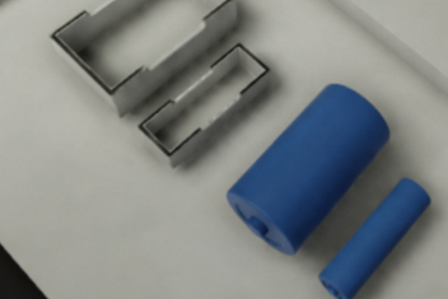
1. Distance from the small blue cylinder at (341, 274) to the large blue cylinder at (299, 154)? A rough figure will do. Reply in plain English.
~2 inches
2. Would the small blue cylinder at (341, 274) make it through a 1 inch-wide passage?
yes
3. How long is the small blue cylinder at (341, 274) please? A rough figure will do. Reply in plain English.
It's 2 inches long.
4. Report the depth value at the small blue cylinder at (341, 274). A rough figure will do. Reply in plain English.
About 10 inches from the camera.
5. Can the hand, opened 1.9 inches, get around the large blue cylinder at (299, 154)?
yes
